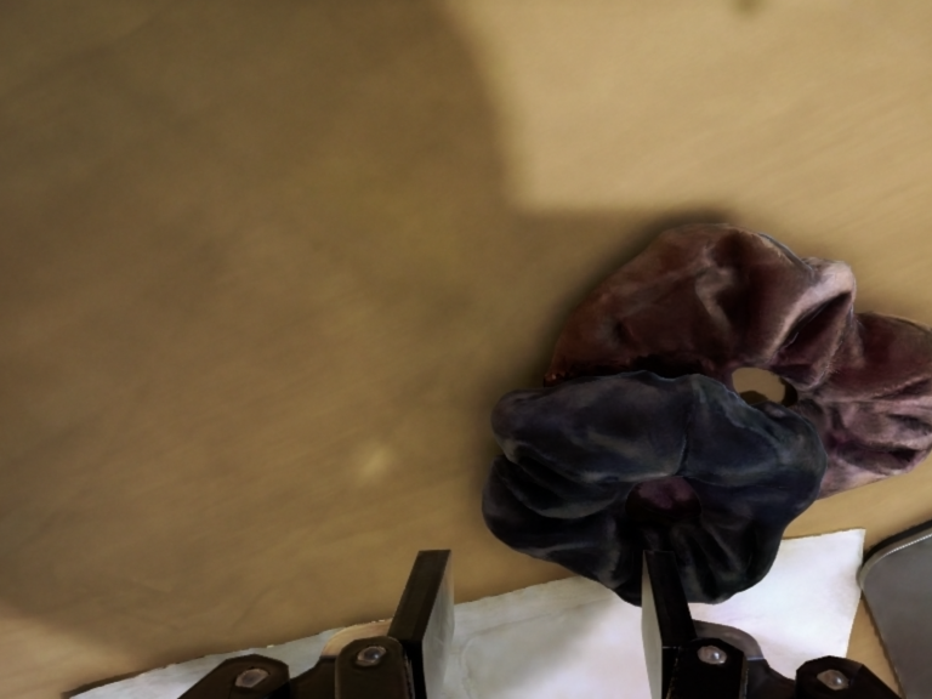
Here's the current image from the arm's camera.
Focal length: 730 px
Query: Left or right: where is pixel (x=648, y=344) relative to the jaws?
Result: right
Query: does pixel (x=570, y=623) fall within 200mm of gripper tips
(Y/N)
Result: Y
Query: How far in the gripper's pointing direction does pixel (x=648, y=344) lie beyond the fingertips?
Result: roughly 21mm
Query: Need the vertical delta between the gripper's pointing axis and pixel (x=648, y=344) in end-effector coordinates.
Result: up by 54mm
